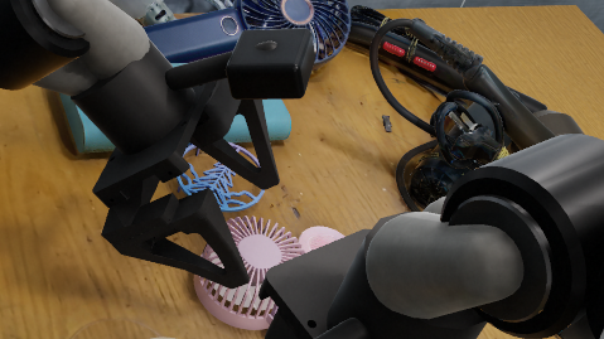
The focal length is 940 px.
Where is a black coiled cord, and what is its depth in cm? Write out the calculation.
Pixel: (477, 148)
Edges: (437, 140), (499, 115)
Size in pixels = √((499 - 437)² + (140 - 115)²) = 67 px
Actual size ≈ 5.0 cm
Distance = focal length × actual size / size in pixels = 940 × 5.0 / 67 = 70.1 cm
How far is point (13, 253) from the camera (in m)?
0.601
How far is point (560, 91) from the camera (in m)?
0.956
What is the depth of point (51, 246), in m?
0.615
